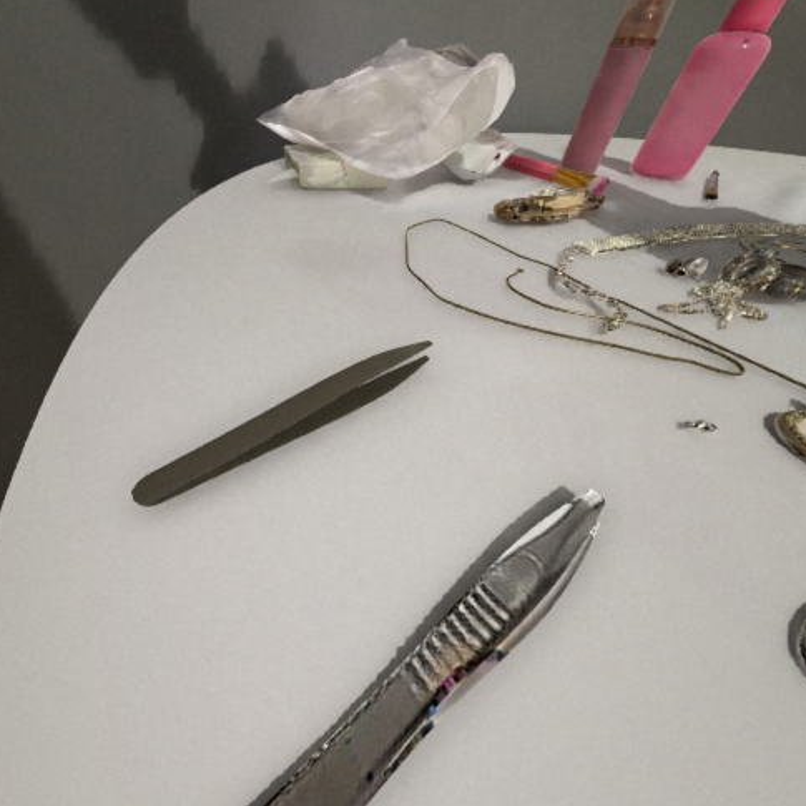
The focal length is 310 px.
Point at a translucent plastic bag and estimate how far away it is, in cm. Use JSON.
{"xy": [404, 137], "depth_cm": 21.2}
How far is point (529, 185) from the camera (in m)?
0.278
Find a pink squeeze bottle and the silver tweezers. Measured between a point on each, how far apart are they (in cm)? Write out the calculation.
Pink squeeze bottle: at (693, 120), depth ≈ 27.8 cm
Silver tweezers: at (471, 627), depth ≈ 5.4 cm
Difference across the image ≈ 41.6 cm
Depth difference = 27.8 - 5.4 = 22.4 cm
Distance = √(difference across the image² + depth difference²) = √(41.6² + 22.4²) = 47.2 cm
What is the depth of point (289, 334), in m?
0.114
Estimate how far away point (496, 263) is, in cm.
16.3
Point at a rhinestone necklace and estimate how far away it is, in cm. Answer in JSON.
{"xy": [655, 235], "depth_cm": 19.6}
